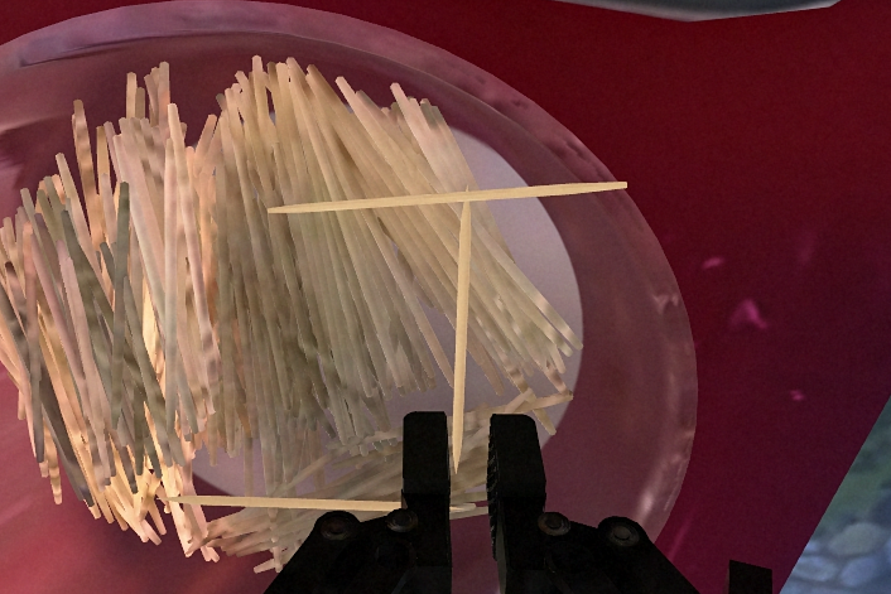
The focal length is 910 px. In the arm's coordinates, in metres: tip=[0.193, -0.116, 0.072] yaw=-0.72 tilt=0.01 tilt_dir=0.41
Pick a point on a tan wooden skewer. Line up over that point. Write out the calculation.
Tan wooden skewer: at (457, 421)
Where the gripper would land: (462, 390)
Offset right in the image ≈ -0.001 m
Offset up in the image ≈ -0.002 m
Image right, in the arm's axes = (cos(yaw), sin(yaw)) = (cos(-0.72), sin(-0.72)) = (0.752, -0.659)
Image up, in the arm's axes = (-sin(yaw), cos(yaw)) = (0.659, 0.752)
Move = offset right × image right + offset up × image up = -0.001 × (0.752, -0.659) + (-0.002) × (0.659, 0.752) = (-0.002, -0.001) m
Target = tip + move = (0.193, -0.116) + (-0.002, -0.001) = (0.191, -0.117) m
Length of the move = √((-0.002)² + (-0.001)²) = 0.002 m
Lined up to begin with (within 0.02 m)? 0.002 < 0.02, so yes
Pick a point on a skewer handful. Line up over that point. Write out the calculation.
Skewer handful: at (333, 342)
Where the gripper would land: (462, 390)
Offset right in the image ≈ -0.025 m
Offset up in the image ≈ 0.015 m
Image right, in the arm's axes = (cos(yaw), sin(yaw)) = (cos(-0.72), sin(-0.72)) = (0.752, -0.659)
Image up, in the arm's axes = (-sin(yaw), cos(yaw)) = (0.659, 0.752)
Move = offset right × image right + offset up × image up = -0.025 × (0.752, -0.659) + 0.015 × (0.659, 0.752) = (-0.009, 0.028) m
Target = tip + move = (0.193, -0.116) + (-0.009, 0.028) = (0.184, -0.088) m
Length of the move = √((-0.009)² + 0.028²) = 0.029 m
Lined up to begin with (within 0.02 m)? 0.029 ≥ 0.02, so no
